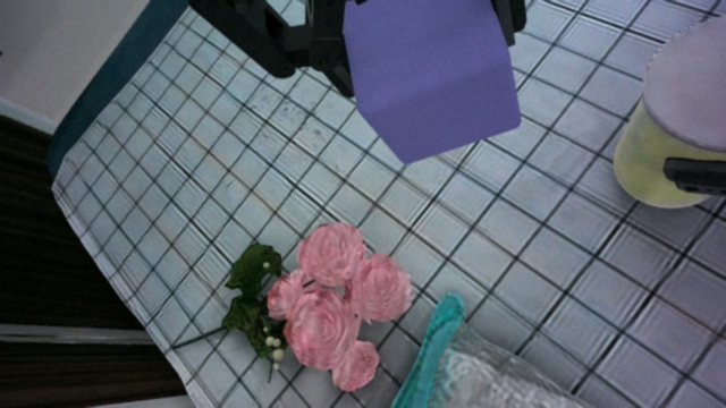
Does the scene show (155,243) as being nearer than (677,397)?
No

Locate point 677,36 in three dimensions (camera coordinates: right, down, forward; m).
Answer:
(0.170, -0.090, 0.243)

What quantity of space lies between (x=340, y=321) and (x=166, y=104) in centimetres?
44.2

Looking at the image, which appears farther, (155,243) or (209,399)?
(155,243)

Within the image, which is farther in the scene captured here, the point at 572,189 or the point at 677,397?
the point at 572,189

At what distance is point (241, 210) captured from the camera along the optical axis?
0.530m

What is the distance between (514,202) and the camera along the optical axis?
0.407 m

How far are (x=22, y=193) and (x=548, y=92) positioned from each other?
3.358 feet

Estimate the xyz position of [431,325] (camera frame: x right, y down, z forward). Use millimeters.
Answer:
(59, 104, 385)

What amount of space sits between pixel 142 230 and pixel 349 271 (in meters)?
0.353

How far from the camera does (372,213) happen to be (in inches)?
18.13

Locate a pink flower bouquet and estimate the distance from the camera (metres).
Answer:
(324, 328), 0.349 metres

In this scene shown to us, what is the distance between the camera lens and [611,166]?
15.10 inches

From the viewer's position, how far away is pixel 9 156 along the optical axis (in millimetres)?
927

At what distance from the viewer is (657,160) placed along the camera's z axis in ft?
0.906

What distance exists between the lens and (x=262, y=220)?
20.20 inches

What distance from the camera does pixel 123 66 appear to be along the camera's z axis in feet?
2.315

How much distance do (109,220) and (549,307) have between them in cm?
56.1
